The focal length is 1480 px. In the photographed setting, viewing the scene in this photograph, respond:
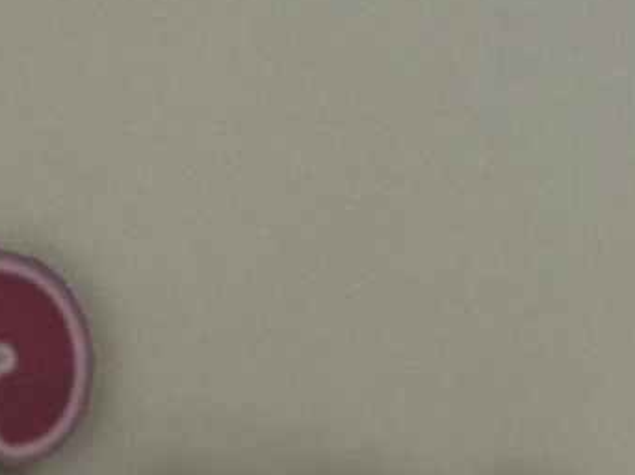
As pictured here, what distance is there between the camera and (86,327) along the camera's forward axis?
0.15m

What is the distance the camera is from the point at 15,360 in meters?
0.15

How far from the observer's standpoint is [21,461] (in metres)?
0.15

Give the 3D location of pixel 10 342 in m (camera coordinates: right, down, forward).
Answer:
(-0.030, 0.010, 0.147)

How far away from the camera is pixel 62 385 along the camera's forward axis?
0.482 feet

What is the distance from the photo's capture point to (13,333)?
0.484 ft

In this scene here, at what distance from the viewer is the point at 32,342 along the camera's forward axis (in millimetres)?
147

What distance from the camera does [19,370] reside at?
14.7cm

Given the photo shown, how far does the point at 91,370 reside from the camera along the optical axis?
0.15m

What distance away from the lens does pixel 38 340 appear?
14.7cm
